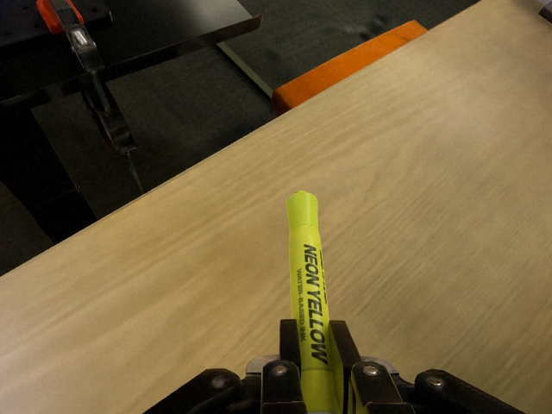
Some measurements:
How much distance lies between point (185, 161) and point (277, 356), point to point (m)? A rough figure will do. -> roughly 1.10 m
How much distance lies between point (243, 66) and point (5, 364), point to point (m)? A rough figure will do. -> roughly 1.30 m
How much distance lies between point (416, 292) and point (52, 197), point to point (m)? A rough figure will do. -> roughly 0.49 m
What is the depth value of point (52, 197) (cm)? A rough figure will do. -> roughly 54 cm
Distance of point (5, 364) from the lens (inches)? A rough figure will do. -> roughly 9 in
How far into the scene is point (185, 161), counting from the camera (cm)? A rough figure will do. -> roughly 119 cm
